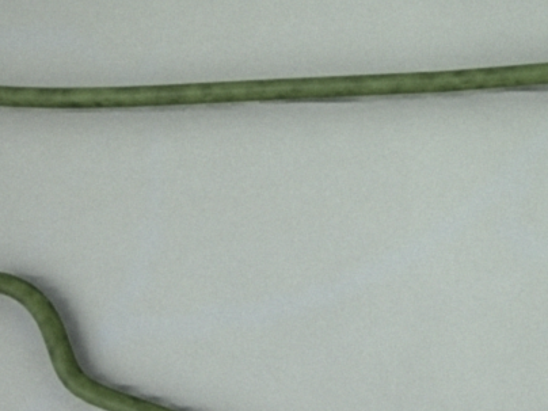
What's the range from the camera to the point at x=250, y=225? I need it in millimetres. Format: JSON
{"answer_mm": 140}
What's the range from the camera to the point at x=91, y=130? I need it in millimetres. Format: JSON
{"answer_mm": 153}
What's the range from the camera to the point at x=233, y=261? I need it in millimetres. Format: JSON
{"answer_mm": 139}
What's the range from the camera to the point at x=44, y=179? I need it in millimetres. Format: JSON
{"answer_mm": 152}
What's the range from the camera to the point at x=4, y=257? I need it in millimetres. Format: JSON
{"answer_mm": 148}
What's the range from the camera to the point at x=250, y=101? I need it in millimetres. Format: JSON
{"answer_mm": 144}
